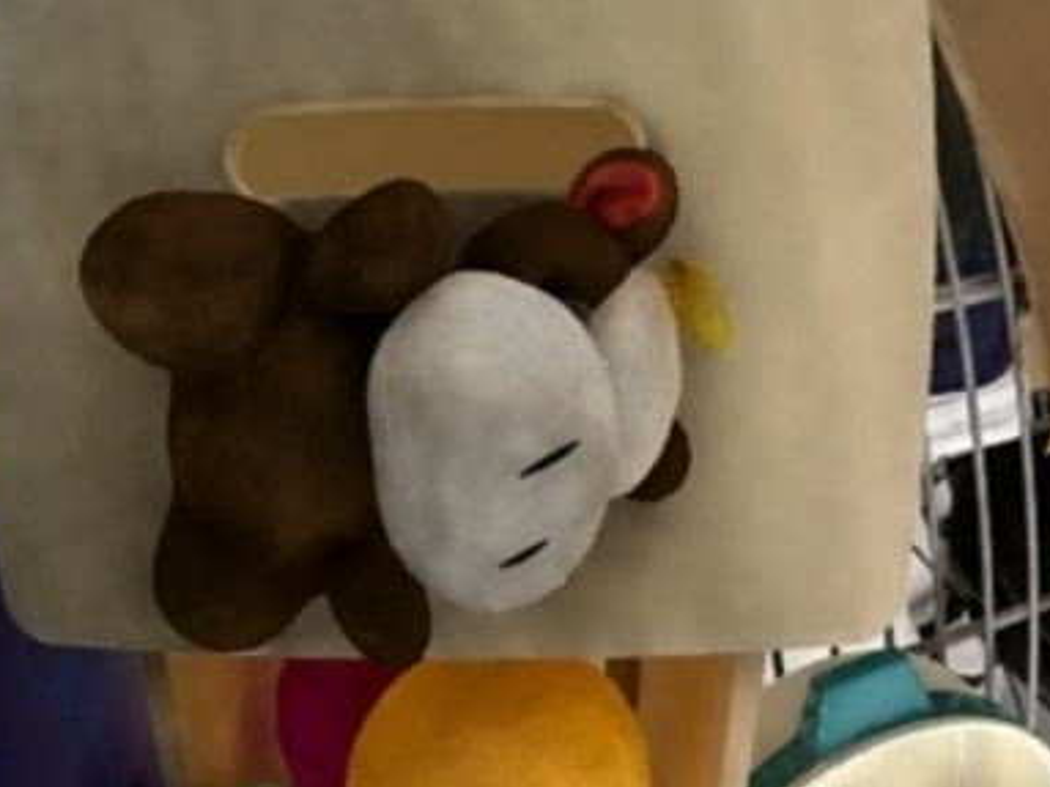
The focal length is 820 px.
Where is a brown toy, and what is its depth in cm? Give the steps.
Pixel: (327, 349)
Endpoints: (167, 440), (679, 393)
Span in the image = √((679 - 167)² + (440 - 393)²) = 514 px
Actual span ≈ 5.8 cm
Distance = focal length · actual span / span in the image = 820 · 5.8 / 514 = 9.3 cm
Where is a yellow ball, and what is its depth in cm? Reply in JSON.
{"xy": [563, 774], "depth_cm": 13.9}
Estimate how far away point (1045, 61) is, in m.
0.167
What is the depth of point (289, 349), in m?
0.084
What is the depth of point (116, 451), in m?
0.114
